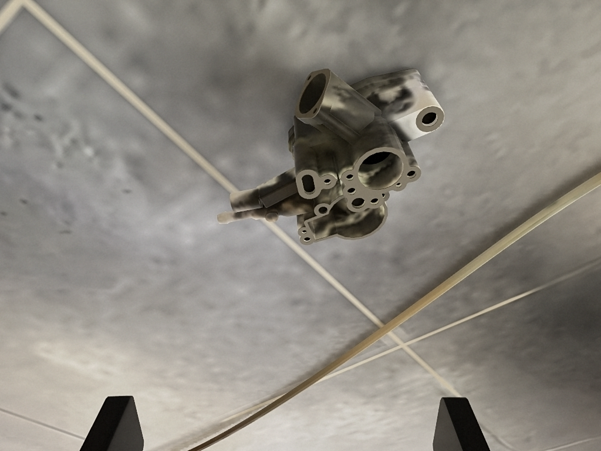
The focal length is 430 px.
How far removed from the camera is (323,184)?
0.23 m

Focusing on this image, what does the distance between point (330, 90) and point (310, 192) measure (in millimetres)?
53

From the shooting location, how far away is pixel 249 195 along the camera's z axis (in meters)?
0.26

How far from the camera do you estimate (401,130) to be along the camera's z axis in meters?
0.24

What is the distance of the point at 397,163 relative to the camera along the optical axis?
23.1 centimetres

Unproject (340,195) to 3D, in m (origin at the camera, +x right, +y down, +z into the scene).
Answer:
(0.023, -0.017, 0.254)

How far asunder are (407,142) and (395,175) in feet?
0.08

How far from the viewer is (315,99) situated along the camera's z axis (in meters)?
0.25

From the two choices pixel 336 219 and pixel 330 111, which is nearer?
pixel 330 111

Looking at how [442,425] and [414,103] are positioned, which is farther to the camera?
[414,103]

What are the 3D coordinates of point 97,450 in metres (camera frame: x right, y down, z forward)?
(-0.049, 0.054, 0.105)

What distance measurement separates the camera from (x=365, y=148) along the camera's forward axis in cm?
21.6

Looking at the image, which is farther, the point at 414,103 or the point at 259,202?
the point at 259,202

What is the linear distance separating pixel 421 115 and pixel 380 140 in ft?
0.11

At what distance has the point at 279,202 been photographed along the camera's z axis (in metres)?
0.27

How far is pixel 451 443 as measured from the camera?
0.11 meters

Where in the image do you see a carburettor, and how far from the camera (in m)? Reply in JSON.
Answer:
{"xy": [340, 158], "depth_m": 0.231}

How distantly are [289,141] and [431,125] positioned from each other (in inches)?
3.45
